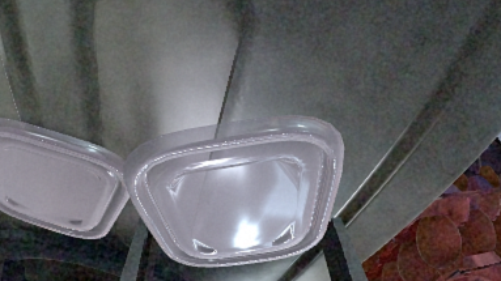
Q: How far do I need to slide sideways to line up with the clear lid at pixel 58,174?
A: left by 82 mm
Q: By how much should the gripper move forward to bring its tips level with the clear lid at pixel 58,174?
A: 15 mm
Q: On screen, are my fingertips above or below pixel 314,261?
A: above
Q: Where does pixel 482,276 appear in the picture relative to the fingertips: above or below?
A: below
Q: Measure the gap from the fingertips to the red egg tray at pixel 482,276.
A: 211 mm
